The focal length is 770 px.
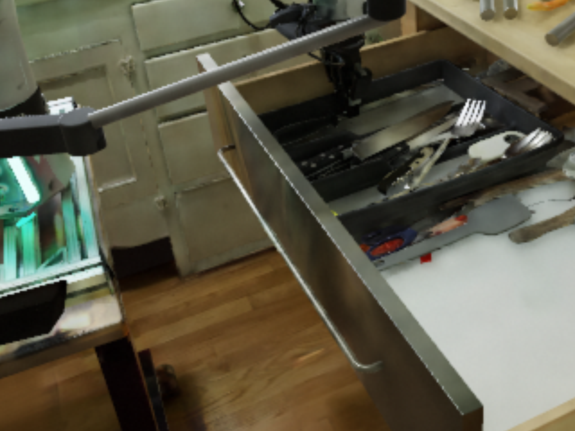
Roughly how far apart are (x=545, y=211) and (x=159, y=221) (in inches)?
45.82

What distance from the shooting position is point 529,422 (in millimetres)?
676

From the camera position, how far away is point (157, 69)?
175.6 cm

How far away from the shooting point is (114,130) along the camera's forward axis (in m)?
1.817

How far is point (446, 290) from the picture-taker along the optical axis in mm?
955

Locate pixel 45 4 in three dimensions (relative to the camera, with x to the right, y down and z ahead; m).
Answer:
(-0.498, -0.438, 1.603)

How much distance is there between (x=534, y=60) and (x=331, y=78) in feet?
1.228

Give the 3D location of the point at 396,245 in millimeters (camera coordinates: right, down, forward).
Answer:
(145, 39, 1024)

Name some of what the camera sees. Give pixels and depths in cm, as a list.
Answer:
- open drawer (525, 392): 81.9 cm

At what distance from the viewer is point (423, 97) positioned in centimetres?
133.4

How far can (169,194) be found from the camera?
77.31 inches

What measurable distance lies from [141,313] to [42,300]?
1.158 metres

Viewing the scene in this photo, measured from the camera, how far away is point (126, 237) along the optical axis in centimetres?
198.4

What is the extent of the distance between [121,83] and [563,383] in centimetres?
124.4

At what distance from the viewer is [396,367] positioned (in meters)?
0.744
